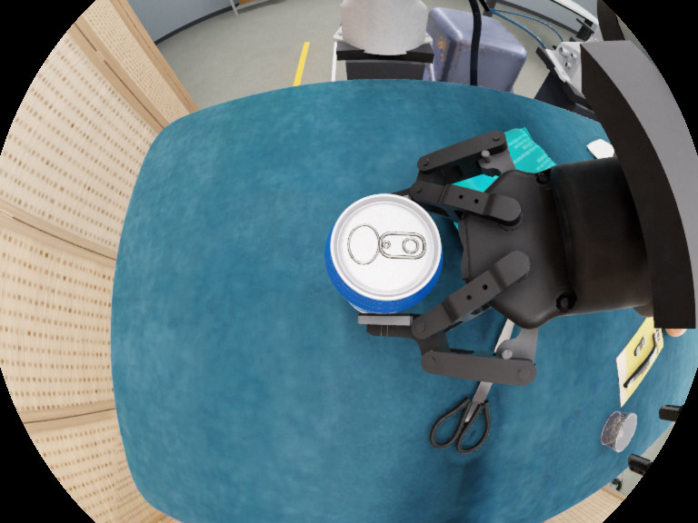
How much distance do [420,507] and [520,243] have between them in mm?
298

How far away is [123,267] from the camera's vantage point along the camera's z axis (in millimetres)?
276

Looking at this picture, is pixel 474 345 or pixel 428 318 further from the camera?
pixel 474 345

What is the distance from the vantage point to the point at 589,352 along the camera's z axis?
0.665 ft

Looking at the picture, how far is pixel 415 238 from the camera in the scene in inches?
4.79

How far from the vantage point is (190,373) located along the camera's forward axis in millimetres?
234

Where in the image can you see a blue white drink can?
[406, 247]

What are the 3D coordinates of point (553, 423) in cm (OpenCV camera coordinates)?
(24.8, 19.7, 18.7)

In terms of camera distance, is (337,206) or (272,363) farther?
(337,206)

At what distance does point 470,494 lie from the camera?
0.177 meters

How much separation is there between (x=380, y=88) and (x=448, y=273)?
28.8 cm

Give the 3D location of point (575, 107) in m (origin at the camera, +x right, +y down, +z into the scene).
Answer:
(0.495, -0.336, 0.311)

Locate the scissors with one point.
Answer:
[471, 417]

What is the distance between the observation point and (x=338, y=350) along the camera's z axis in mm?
233

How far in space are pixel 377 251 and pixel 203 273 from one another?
23.5cm

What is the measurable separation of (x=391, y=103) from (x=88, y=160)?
2.691 ft

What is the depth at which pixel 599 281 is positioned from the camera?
0.062 m

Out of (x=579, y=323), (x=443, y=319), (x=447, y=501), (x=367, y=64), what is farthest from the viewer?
(x=367, y=64)

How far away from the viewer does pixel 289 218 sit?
270 millimetres
